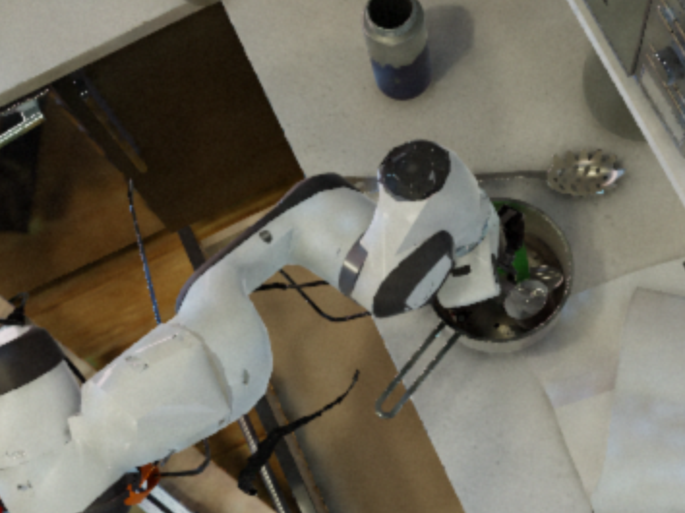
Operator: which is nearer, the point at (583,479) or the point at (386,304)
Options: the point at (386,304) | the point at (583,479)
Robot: the point at (386,304)
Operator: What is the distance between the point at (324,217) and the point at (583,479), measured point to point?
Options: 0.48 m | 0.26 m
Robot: 0.48 m
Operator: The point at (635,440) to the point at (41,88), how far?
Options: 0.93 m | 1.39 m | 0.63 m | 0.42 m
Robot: 0.93 m
